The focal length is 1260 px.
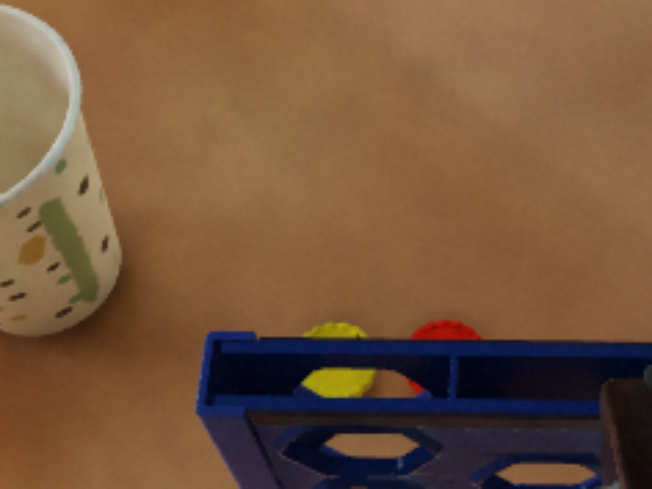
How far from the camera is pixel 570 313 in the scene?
479mm

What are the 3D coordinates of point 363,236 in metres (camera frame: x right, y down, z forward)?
(0.015, -0.003, 0.507)

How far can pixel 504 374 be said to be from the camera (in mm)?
218

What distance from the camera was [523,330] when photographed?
47.8cm

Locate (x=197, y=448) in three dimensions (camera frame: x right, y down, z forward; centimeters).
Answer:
(-4.6, 7.4, 47.2)

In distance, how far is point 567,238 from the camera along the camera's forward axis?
1.622 feet

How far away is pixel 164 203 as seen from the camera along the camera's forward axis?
0.526 metres

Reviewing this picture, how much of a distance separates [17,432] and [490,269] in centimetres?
18.6

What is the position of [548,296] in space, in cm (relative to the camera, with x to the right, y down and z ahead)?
(8.6, 2.0, 48.3)

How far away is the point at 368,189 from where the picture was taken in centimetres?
51.7

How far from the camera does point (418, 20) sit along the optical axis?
1.826ft

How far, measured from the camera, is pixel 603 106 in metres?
0.523

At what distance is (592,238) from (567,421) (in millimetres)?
297

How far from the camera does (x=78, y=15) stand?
580 millimetres
